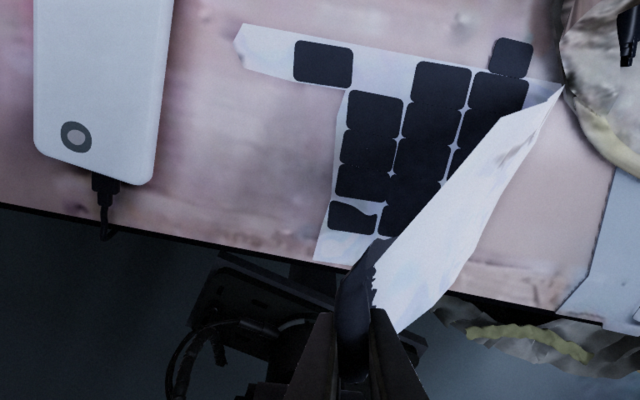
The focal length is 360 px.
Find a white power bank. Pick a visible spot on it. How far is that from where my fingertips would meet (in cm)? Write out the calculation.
Where the fingertips would meet: pixel (351, 323), depth: about 10.1 cm
White power bank: pixel (115, 58), depth: about 22.9 cm
Forward = object depth - fingertip depth = 22.9 - 10.1 = 12.8 cm
Right of the fingertips: about -14.1 cm
Down from the fingertips: about -12.6 cm
Distance = sqrt(forward^2 + right^2 + down^2) = sqrt(12.8^2 + (-14.1)^2 + (-12.6)^2) = 22.8 cm
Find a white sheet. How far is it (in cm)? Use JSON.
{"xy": [387, 222], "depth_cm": 28.3}
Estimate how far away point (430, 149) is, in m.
0.262
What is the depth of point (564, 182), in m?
0.273
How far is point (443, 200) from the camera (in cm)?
11.8
